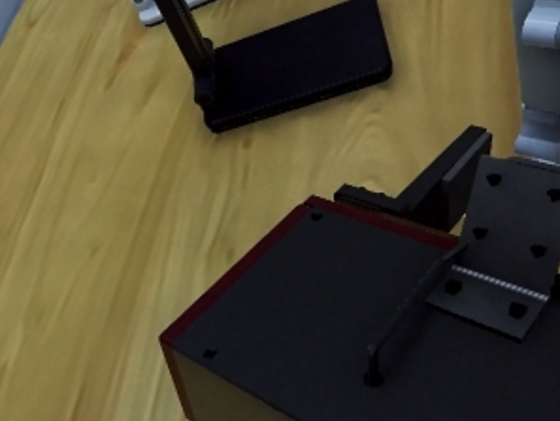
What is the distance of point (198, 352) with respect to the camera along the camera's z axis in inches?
7.64

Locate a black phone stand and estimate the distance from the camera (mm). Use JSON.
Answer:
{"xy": [329, 42], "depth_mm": 398}

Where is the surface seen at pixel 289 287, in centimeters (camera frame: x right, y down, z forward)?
(0.2, 2.5, 21.2)

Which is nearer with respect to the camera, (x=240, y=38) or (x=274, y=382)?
(x=274, y=382)

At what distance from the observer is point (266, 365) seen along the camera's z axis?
188mm

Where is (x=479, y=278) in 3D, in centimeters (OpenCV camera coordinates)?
(5.7, 2.0, 20.3)

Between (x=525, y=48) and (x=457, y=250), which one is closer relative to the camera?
(x=457, y=250)

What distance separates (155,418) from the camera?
0.304m

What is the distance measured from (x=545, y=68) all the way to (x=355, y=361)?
130 mm

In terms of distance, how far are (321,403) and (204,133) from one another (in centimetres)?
25.4

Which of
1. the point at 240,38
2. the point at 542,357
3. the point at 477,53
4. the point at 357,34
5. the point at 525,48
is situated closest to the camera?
the point at 542,357

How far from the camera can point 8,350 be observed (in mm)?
356

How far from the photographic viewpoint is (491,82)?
0.356 meters

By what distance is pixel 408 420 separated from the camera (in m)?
0.170

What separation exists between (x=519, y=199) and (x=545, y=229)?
0.034ft

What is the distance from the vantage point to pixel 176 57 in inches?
17.93

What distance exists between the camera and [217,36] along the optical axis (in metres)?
0.453

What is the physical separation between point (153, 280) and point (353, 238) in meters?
0.158
